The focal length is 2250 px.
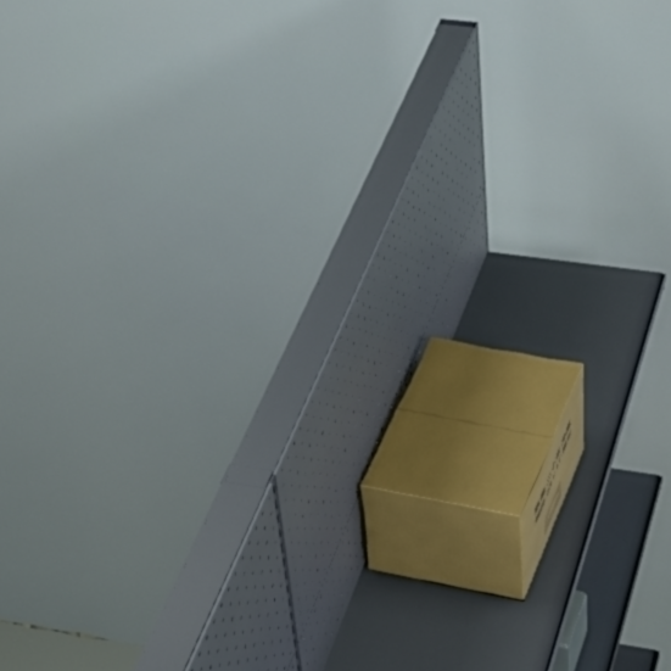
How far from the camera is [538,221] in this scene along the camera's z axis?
13.261 ft

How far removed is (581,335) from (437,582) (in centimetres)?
56.9

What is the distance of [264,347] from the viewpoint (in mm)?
4450

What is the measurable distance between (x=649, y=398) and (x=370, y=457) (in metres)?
1.209

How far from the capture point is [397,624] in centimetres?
311.5

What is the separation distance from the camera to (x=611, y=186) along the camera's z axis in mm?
3945

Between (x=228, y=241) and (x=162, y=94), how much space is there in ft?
1.118

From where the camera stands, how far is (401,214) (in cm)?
315.1

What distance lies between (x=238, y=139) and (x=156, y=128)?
16.0 centimetres

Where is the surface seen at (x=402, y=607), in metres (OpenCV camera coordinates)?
(0.093, 0.377, 3.139)

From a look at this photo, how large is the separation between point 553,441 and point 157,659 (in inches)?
32.24

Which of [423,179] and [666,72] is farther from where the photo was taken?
[666,72]

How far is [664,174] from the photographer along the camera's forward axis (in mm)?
3895

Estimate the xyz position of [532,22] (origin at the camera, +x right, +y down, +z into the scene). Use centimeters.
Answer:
(33.1, -52.4, 377.1)

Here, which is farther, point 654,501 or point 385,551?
point 654,501

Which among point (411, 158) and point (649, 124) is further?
point (649, 124)

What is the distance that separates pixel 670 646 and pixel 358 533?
5.545 feet

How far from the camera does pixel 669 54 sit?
12.246 ft

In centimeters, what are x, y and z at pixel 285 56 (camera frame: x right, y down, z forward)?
(-8.8, -49.2, 396.9)

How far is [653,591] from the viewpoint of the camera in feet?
15.013

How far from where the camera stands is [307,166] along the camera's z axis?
4.117m
